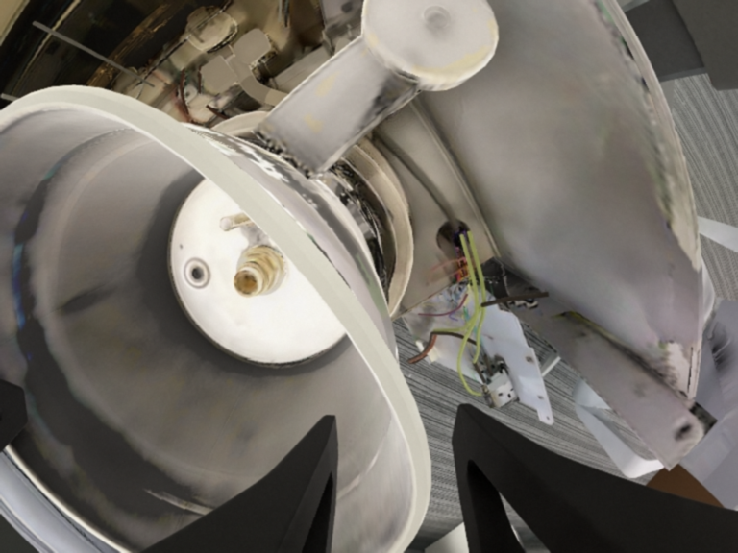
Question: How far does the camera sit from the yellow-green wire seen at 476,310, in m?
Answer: Roughly 0.23 m from the viewpoint.

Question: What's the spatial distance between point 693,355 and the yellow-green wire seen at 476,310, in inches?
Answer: I get 6 in.

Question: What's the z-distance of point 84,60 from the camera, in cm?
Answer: 10 cm or so.

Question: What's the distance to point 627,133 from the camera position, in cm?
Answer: Somewhere near 6 cm.

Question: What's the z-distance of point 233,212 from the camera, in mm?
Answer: 192 mm or so.

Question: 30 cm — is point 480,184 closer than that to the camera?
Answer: Yes.

